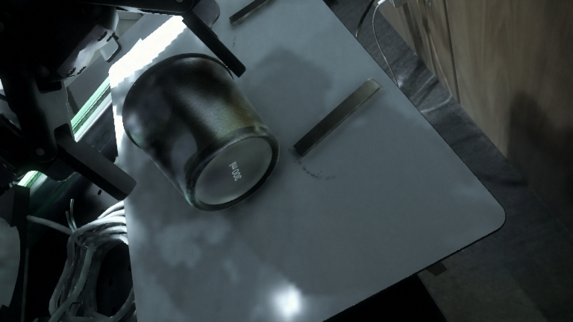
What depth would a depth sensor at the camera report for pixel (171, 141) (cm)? 16
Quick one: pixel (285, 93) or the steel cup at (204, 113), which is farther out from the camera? pixel (285, 93)
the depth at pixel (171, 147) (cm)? 16
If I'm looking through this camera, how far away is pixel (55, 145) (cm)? 17
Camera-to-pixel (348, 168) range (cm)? 18
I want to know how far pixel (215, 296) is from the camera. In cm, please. 19
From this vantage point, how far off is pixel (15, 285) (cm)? 29
